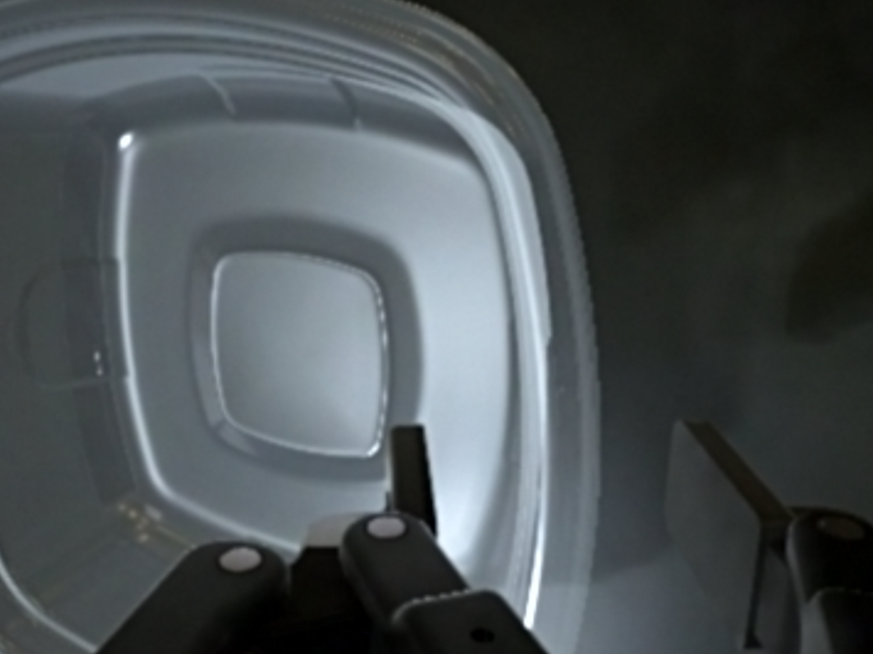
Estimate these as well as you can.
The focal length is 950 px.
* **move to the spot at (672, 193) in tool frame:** right 0.031 m, up 0.044 m, forward 0.038 m
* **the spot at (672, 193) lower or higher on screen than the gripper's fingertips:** higher
